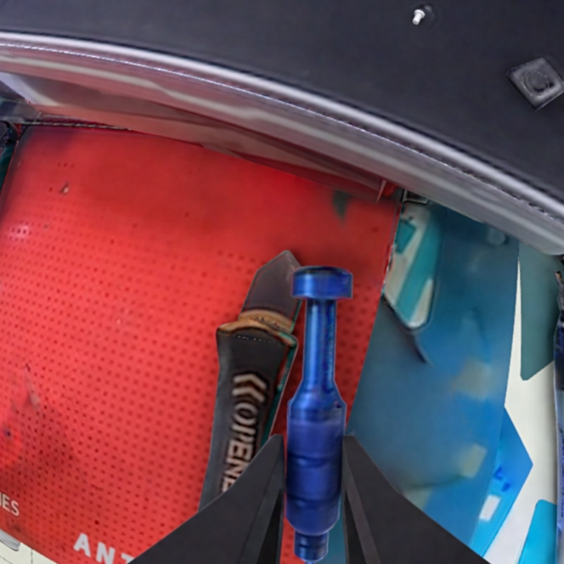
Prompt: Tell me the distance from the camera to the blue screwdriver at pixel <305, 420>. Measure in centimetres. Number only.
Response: 10.3

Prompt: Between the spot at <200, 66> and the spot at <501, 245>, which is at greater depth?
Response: spot at <501, 245>

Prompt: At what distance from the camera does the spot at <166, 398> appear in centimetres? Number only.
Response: 14.2

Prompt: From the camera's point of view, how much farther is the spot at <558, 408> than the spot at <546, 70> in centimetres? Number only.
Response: 3.6

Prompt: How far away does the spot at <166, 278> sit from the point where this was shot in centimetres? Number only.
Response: 14.7

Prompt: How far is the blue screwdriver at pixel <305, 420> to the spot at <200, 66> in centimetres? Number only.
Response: 9.0

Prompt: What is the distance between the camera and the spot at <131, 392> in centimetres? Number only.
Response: 14.4

